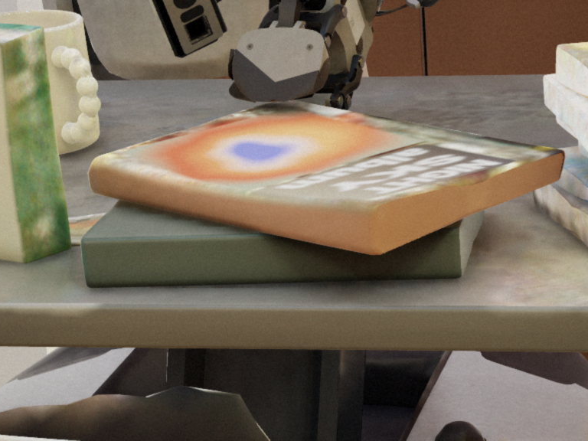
[request] Checking: how far is the night sky album book at pixel (331, 159) from my camera right now?
A: 0.81 meters
B: 0.41 meters
C: 1.62 meters
[reply] C
[request] Report the point-to-point distance between the night sky album book at pixel (331, 159) and pixel (139, 170).
A: 0.06 meters
B: 0.11 meters
[reply] B
[request] Quick check: how far is pixel (411, 17) from pixel (154, 367)?
A: 3.09 meters
B: 1.67 meters
C: 0.90 meters
D: 5.71 meters
[reply] C
[request] Please determine how far apart pixel (511, 51) and pixel (217, 271) are.
A: 1.10 meters
B: 1.97 meters
[reply] B
